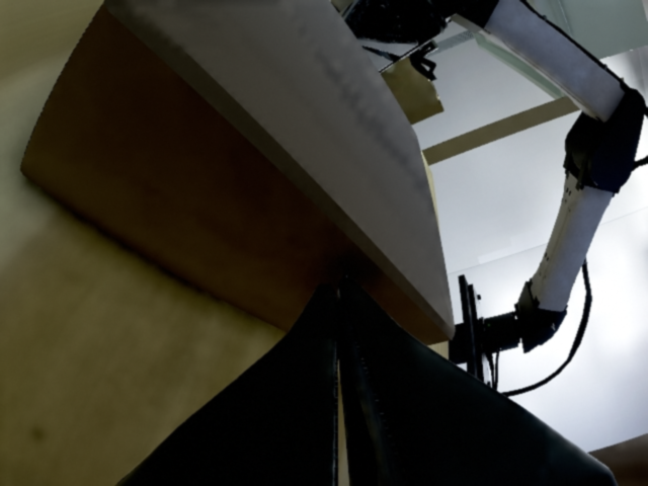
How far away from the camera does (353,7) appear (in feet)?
0.660

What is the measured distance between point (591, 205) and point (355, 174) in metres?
0.397

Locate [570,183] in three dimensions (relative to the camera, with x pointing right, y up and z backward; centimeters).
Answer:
(31.9, 7.7, -34.5)

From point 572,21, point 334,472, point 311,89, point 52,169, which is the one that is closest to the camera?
point 334,472

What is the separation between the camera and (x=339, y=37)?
5.21 inches

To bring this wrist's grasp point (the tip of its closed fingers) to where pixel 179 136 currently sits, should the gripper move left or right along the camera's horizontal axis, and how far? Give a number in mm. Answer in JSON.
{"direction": "left", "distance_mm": 30}

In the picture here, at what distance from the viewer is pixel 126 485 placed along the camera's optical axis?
0.73 inches

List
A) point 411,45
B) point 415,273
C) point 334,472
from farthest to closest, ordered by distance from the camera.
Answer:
point 411,45, point 415,273, point 334,472

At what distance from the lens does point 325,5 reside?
0.136 metres

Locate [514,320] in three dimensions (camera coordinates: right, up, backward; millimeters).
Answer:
(306, -124, -465)

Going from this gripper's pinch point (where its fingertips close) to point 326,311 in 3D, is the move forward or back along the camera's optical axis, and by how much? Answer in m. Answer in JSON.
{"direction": "back", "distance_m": 0.024}

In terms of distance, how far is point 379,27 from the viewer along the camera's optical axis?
0.745ft

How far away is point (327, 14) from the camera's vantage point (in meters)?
0.131

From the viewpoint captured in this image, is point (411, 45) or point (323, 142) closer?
point (323, 142)

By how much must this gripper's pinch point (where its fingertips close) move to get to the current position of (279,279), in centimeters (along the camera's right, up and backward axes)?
(-1.6, 0.4, -0.8)

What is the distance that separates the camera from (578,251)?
14.11 inches

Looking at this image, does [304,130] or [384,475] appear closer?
[384,475]

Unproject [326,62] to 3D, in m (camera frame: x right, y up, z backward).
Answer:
(0.001, 0.061, -0.102)

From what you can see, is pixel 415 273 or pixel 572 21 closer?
pixel 415 273

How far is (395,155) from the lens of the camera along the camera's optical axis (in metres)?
0.139

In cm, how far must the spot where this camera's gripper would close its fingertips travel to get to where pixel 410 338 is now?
4.2

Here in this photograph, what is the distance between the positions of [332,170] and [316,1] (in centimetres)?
10.4

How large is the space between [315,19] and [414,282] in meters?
0.106

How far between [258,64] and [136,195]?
0.041 meters

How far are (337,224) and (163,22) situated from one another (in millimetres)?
54

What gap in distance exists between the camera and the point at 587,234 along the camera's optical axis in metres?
0.343
